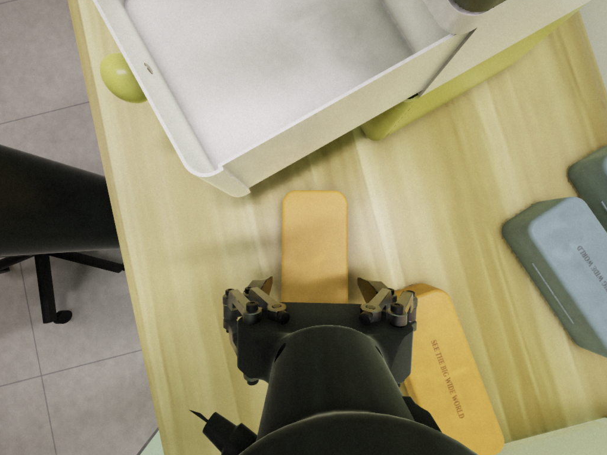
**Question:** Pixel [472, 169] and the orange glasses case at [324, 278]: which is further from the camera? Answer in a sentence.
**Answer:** That would be pixel [472, 169].

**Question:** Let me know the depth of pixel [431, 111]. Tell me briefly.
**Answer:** Around 252 millimeters.

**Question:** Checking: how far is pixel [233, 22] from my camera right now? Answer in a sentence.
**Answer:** I'd say 179 millimeters.

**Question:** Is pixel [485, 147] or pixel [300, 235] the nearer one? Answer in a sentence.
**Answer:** That would be pixel [300, 235].

